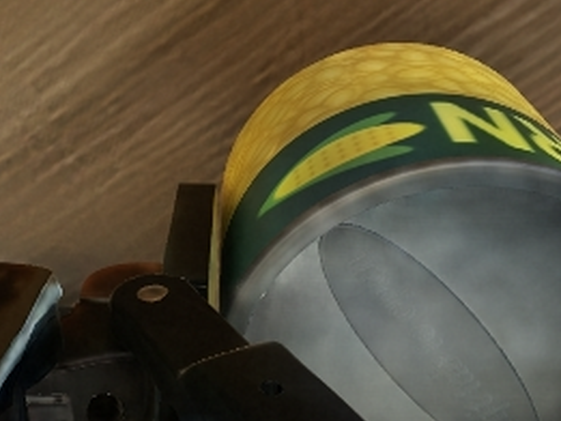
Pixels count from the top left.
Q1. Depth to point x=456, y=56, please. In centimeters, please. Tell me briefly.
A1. 16.0 centimetres, roughly.

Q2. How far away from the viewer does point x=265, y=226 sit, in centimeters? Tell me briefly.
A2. Roughly 12.3 centimetres from the viewpoint.

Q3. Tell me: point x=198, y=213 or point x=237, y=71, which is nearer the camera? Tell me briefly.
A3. I'd say point x=198, y=213.

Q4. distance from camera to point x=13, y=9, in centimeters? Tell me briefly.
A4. I'd estimate 19.7 centimetres.

